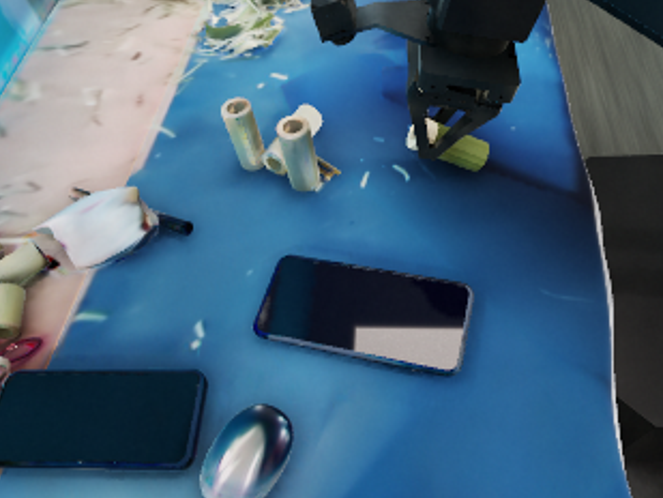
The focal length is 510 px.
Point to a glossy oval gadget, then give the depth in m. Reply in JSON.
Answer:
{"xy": [260, 428], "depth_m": 0.315}

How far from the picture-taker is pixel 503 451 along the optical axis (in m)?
0.313

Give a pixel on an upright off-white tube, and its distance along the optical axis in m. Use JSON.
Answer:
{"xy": [241, 123], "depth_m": 0.448}

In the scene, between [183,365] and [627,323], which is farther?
[627,323]

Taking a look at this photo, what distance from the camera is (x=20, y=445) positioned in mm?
340

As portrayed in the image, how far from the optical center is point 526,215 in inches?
16.68

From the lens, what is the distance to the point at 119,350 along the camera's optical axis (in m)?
0.391

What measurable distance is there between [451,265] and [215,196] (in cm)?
22.2

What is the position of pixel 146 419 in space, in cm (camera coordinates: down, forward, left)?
(12.0, 34.1, 12.7)

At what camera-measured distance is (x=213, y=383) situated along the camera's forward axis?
365 millimetres

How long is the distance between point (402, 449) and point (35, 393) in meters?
0.267

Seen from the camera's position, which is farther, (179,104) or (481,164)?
(179,104)

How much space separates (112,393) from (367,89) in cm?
37.6

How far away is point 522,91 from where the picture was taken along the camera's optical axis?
51.4 cm

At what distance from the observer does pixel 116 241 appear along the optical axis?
443mm

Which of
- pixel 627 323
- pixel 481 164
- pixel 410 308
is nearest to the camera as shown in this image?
pixel 410 308

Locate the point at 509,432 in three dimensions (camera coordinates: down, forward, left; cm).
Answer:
(12.1, 32.0, -11.6)

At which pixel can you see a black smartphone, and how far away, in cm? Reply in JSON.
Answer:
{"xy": [134, 404], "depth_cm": 34.9}

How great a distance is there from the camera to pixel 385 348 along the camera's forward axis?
1.175ft

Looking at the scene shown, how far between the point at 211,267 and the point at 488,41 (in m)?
0.262
